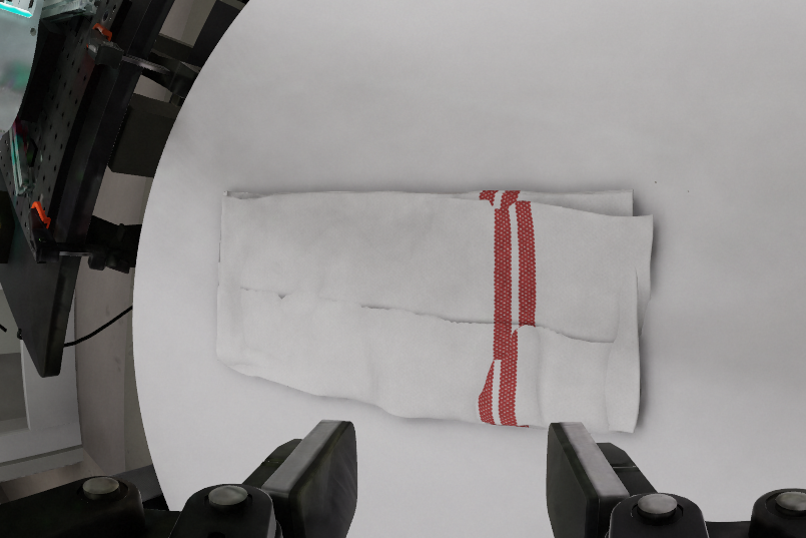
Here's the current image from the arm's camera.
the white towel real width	14 centimetres.
